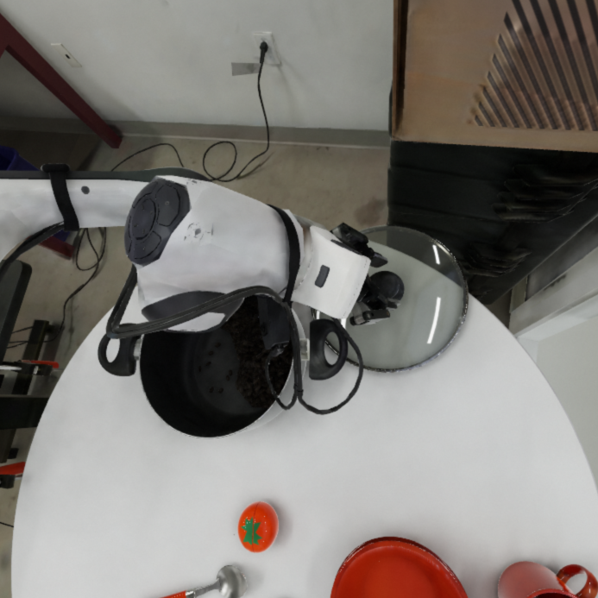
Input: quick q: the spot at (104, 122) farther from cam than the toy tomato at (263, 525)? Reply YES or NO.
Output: YES
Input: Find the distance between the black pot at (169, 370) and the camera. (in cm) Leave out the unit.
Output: 57.5
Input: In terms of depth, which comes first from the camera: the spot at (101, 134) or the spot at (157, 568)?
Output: spot at (157, 568)
